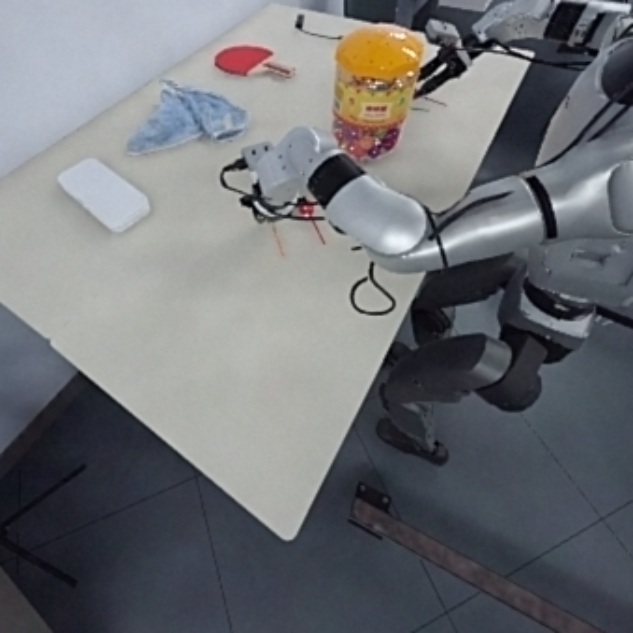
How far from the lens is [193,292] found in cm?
56.0

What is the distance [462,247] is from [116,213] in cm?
54.6

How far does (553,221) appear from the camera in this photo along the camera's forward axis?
327 millimetres

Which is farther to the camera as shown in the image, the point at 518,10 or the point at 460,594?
the point at 460,594

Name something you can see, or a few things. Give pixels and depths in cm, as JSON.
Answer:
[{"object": "red table tennis paddle", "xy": [243, 66], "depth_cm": 84.5}, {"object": "light blue cloth", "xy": [180, 126], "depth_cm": 71.4}, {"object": "jar", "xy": [370, 135], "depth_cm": 65.8}]

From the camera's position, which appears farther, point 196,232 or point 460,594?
point 460,594

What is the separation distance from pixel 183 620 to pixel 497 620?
2.480 ft

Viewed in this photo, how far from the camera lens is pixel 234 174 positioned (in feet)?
2.23

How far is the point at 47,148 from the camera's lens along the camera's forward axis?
677mm

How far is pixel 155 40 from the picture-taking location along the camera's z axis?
779 mm

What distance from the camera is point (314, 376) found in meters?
0.52

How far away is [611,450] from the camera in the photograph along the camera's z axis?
4.484ft

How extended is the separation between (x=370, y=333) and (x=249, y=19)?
112.4 cm

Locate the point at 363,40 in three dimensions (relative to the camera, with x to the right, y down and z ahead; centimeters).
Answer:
(6.9, -46.8, 54.4)

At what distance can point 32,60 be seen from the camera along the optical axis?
1.859 feet

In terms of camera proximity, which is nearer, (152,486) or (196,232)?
(196,232)

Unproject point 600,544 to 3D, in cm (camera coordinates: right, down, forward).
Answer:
(69.2, 52.6, 125.9)

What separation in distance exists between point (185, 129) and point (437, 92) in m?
0.61
